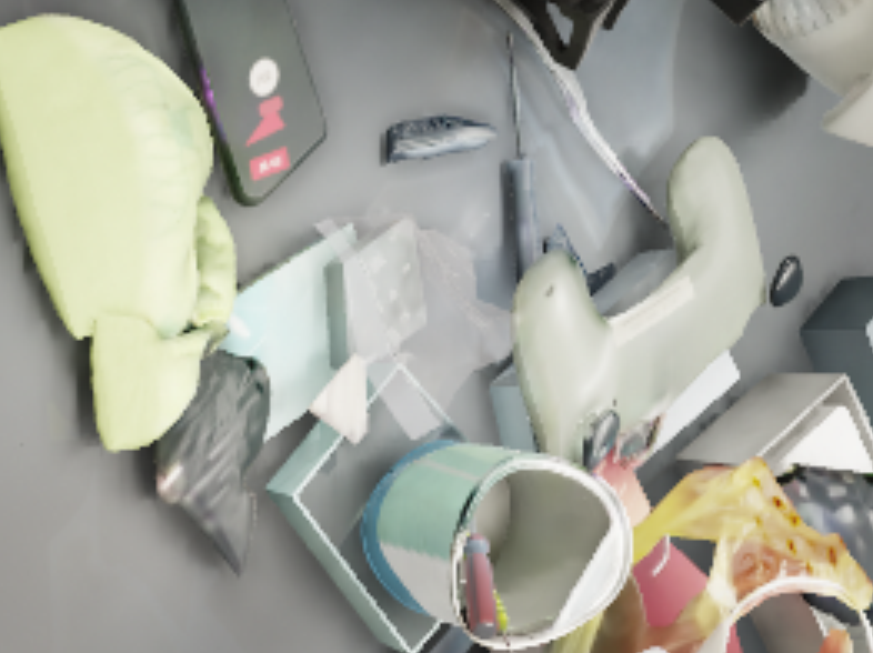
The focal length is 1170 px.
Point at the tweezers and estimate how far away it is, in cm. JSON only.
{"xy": [574, 94], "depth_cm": 67.9}
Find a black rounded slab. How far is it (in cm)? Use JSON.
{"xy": [268, 111], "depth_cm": 59.4}
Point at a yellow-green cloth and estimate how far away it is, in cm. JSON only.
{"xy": [71, 121], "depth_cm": 54.0}
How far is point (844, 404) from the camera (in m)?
0.733
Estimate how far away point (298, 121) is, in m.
0.601
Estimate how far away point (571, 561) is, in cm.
60.0
